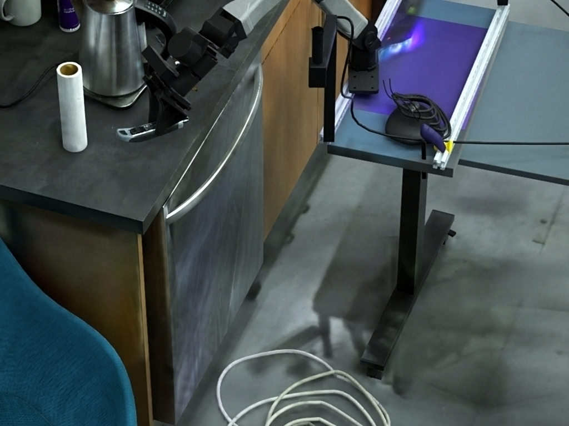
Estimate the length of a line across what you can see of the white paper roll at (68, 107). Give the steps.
True span ≈ 5.0 cm
Endpoints: (60, 108), (83, 106)
Apparent span = √((83 - 60)² + (108 - 106)²) = 23 px
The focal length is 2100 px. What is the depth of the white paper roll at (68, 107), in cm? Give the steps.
Distance = focal length · true span / apparent span = 2100 · 5.0 / 23 = 456.5 cm
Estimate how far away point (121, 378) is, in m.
4.51
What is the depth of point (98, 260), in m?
4.54
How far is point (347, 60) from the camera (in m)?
4.21
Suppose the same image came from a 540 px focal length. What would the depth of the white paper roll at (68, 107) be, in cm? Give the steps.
Distance = focal length · true span / apparent span = 540 · 5.0 / 23 = 117.4 cm
